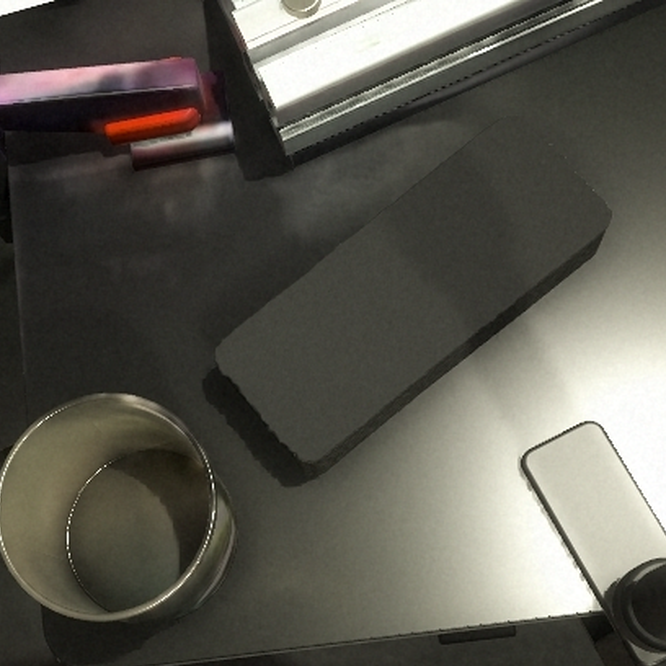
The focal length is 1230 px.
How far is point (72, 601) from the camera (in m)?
0.380
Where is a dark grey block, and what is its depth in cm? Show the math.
Pixel: (371, 284)
Opposite edges: (258, 417), (571, 165)
Span in the image = sqrt((571 - 258)**2 + (417 - 165)**2) = 402 px
Actual span ~ 12.9 cm
Depth = focal length * actual span / span in the image = 1230 * 12.9 / 402 = 39.5 cm
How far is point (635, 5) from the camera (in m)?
0.426
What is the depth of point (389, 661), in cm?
123.7
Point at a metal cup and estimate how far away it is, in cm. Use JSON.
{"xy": [131, 542], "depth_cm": 41.7}
